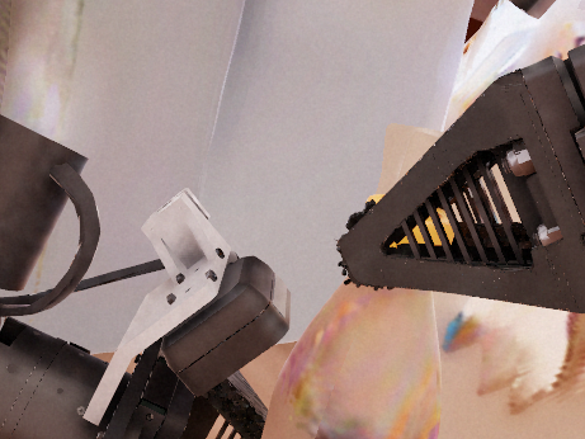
Query: How much more remote from the camera is the spot at pixel <557, 312> than the spot at pixel <390, 317>, in inches? A rough figure will do. Format: JSON
Result: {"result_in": 6}
Query: How much farther off is the spot at pixel <183, 272> than the spot at pixel <458, 240>, in inches? A rough figure will do. Format: JSON
Result: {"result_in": 2}
Query: Could you estimate how far the spot at pixel <295, 433> is from the camera, in inches? A rough figure will do. Format: JSON
Result: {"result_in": 11}
Query: Depth-wise, the spot at pixel <185, 357> or the spot at pixel <477, 38>: which comes first? Format: JSON
Result: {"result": "spot at pixel <185, 357>"}
Query: Distance, the spot at pixel <557, 312> to the spot at pixel <458, 240>, in inches? A rough figure will do. Format: JSON
Result: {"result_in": 8}
Query: Compute the norm of the vector from the spot at pixel <477, 38> to the spot at pixel <295, 433>. I need it in inches. A rough figure will do. Format: JSON
Result: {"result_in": 16}
